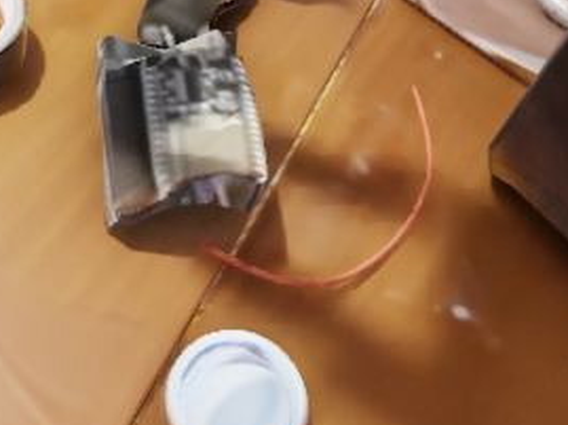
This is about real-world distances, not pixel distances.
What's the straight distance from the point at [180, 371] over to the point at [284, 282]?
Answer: 3.8 cm
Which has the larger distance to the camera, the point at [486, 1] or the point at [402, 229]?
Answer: The point at [486, 1]
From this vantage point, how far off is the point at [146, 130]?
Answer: 23.4 cm
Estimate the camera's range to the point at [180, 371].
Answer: 21.5 cm
